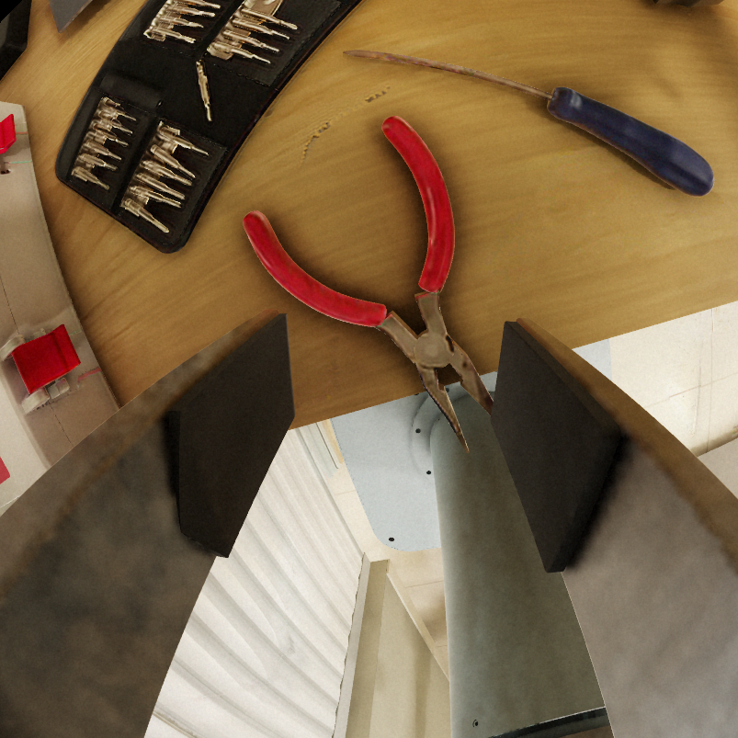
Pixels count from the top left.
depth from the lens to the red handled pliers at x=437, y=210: 11.1 centimetres
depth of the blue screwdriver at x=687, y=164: 8.4 centimetres
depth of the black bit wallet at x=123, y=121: 11.7 centimetres
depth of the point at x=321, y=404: 15.0 centimetres
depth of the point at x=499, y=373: 8.9 centimetres
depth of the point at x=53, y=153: 12.7 centimetres
